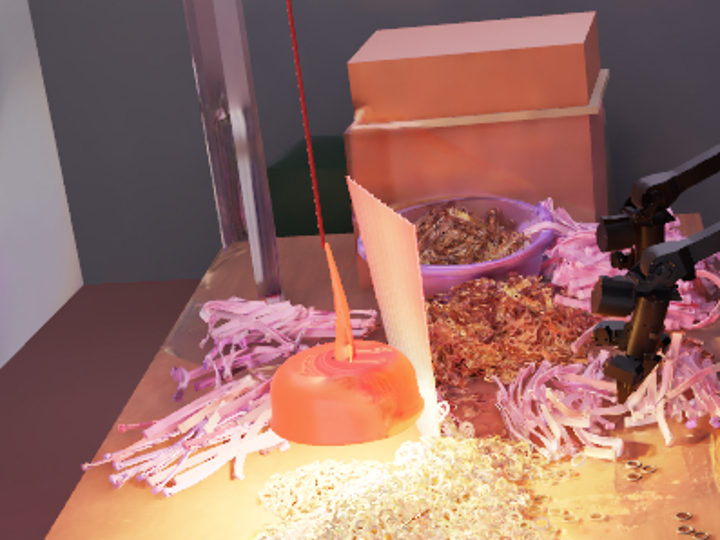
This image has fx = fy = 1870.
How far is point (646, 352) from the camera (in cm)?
319.6
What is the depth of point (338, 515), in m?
3.06
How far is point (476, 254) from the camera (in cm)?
405.4
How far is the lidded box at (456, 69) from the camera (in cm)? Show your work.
Actual size ≈ 58.0 cm
Edges: (350, 79), (600, 57)
Size in pixels = √((600 - 350)² + (79 - 57)²) = 251 px
Distance = focal length × actual size / size in pixels = 1870 × 58.0 / 251 = 432.1 cm
